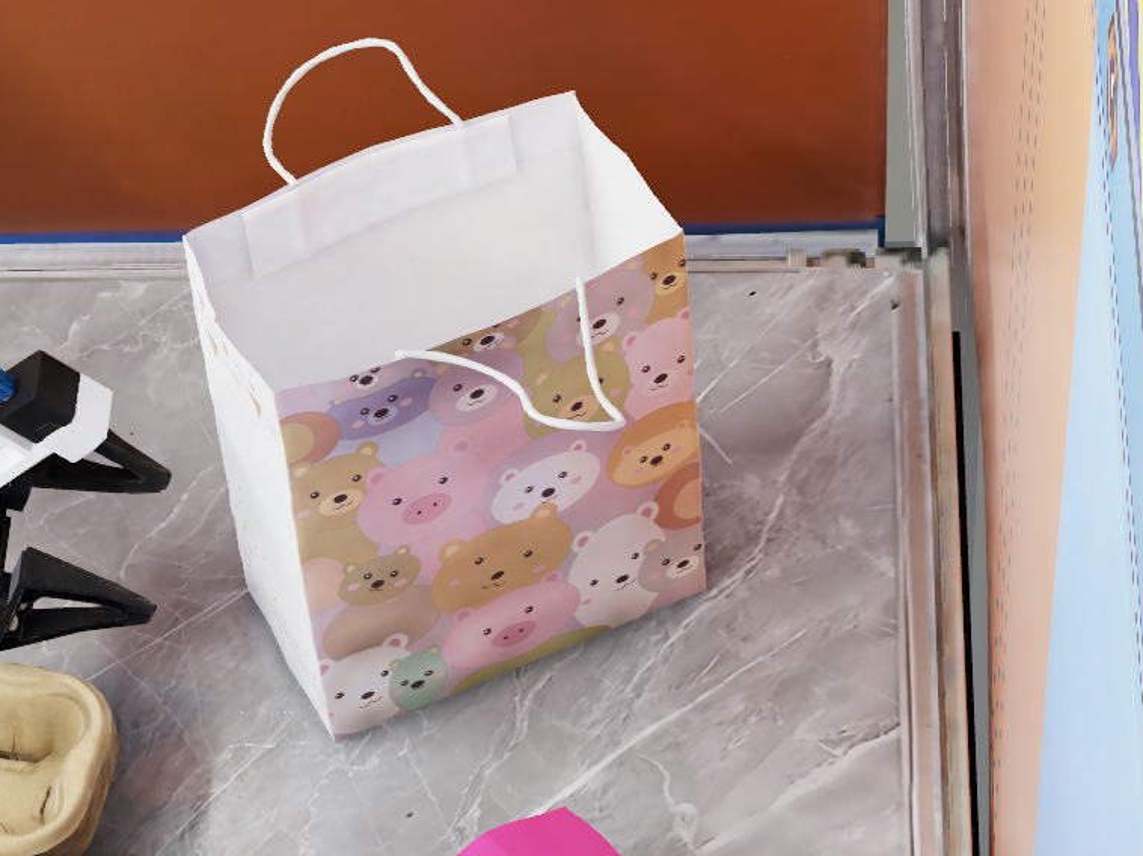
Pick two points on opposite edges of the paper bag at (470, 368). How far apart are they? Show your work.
Actual span ~ 23.3 cm
Edges: (215, 415), (690, 328)
Apparent span = sqrt((690 - 215)**2 + (415 - 328)**2) = 483 px
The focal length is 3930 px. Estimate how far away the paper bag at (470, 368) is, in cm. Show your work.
Distance = focal length * actual span / apparent span = 3930 * 23.3 / 483 = 189.6 cm
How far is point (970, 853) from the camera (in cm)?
193.0
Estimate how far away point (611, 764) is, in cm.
195.4
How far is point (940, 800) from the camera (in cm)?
194.0
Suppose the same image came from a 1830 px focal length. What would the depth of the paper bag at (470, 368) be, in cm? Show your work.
Distance = focal length * actual span / apparent span = 1830 * 23.3 / 483 = 88.3 cm
